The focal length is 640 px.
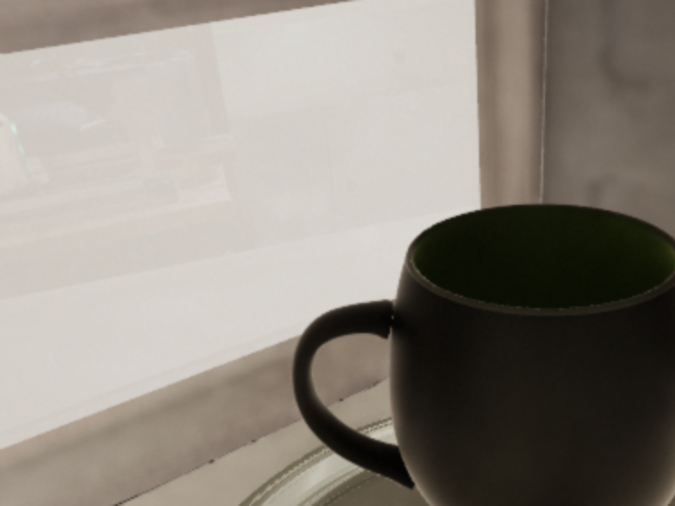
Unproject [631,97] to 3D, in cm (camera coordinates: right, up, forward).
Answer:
(13.9, 7.3, 30.6)

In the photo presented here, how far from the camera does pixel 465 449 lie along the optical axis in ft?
0.64

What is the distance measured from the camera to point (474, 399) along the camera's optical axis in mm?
188

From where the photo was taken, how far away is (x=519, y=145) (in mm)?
360

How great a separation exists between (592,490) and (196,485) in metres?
0.17

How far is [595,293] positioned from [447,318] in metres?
0.10

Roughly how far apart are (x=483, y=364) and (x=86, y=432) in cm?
19.9

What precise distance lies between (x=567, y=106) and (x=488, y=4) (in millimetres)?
67

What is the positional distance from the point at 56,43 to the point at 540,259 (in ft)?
0.68

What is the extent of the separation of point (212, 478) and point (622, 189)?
247 mm

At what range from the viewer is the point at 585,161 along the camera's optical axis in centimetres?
33.8

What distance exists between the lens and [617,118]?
0.32 metres

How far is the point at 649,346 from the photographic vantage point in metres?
0.18

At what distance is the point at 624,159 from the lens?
1.044 feet

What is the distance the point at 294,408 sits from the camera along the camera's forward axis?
33.1 cm

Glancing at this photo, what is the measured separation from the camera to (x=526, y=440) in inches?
7.24

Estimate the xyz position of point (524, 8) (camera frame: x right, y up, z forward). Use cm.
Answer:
(9.6, 12.4, 33.2)

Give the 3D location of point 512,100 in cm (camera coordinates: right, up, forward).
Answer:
(9.5, 8.2, 35.1)
